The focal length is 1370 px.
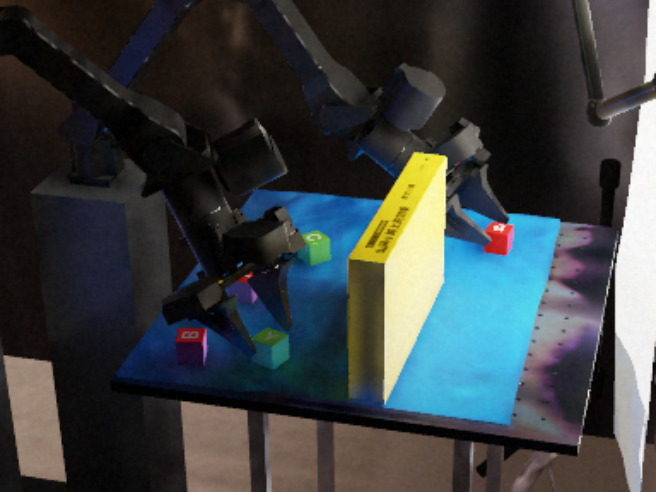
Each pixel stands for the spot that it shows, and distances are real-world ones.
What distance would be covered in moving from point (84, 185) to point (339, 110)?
1.404ft

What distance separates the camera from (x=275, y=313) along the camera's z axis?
152.1 centimetres

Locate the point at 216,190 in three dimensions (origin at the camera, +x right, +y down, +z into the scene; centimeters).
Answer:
(-11.9, -5.9, 146.7)

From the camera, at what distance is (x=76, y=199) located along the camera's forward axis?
1.895 m

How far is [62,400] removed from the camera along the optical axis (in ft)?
6.777

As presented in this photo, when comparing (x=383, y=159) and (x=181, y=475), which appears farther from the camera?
(x=181, y=475)

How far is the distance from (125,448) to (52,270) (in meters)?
0.305

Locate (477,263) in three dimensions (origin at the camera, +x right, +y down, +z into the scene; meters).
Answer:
(0.185, 0.022, 1.697)

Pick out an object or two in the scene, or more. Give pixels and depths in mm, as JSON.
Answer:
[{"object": "green cube", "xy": [272, 340], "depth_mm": 1484}, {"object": "red cube", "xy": [494, 246], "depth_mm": 1713}, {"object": "yellow box", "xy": [383, 279], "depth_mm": 1358}]

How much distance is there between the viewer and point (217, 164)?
4.739 feet

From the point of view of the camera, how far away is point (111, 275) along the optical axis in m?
1.938

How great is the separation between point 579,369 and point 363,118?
0.428m

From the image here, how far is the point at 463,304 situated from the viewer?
1608 mm

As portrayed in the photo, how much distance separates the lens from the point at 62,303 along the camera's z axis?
1.983m

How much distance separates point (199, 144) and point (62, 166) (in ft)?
1.929

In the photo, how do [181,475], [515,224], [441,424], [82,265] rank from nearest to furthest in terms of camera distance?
[441,424] → [515,224] → [82,265] → [181,475]

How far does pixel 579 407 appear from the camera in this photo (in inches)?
55.90

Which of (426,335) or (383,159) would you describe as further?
(383,159)
